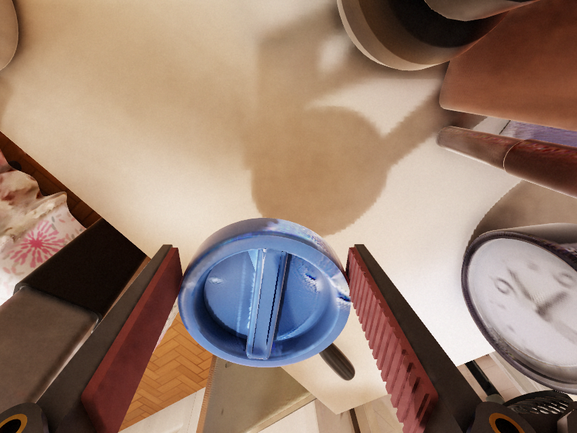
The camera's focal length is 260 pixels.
proximity winner the screwdriver at (341, 360) vs the slender tube at (495, 146):
the slender tube
measured depth of point (94, 249):
0.570 m
the screwdriver at (341, 360) to the slender tube at (495, 146) dist:
0.214 m
point (103, 228) vs point (54, 361) farther:
point (103, 228)
